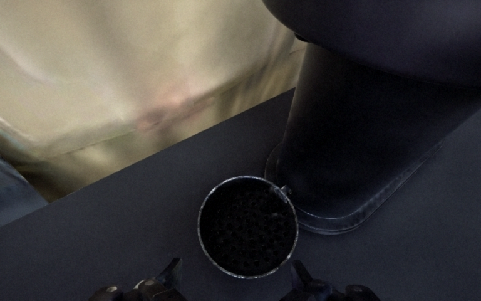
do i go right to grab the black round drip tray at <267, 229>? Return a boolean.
true
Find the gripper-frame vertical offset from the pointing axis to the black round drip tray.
up 2.7 centimeters
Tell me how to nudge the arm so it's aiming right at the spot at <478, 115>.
right 35.8 centimeters / up 16.5 centimeters
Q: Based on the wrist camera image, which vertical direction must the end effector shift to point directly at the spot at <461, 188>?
up
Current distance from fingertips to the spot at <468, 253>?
23.2 centimeters
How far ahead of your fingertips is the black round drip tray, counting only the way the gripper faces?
1.3 centimeters
